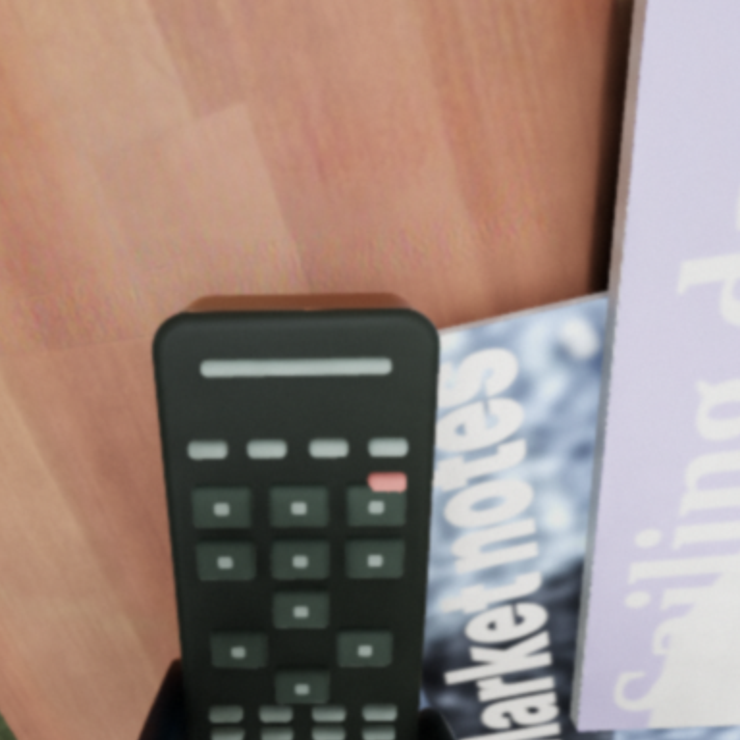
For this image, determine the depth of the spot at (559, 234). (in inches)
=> 5.3in
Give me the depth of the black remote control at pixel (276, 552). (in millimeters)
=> 82mm
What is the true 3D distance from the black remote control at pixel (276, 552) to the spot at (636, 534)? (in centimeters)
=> 10.4cm
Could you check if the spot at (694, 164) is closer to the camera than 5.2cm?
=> no
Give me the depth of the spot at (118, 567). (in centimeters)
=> 15.2cm
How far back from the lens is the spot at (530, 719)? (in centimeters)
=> 16.8cm
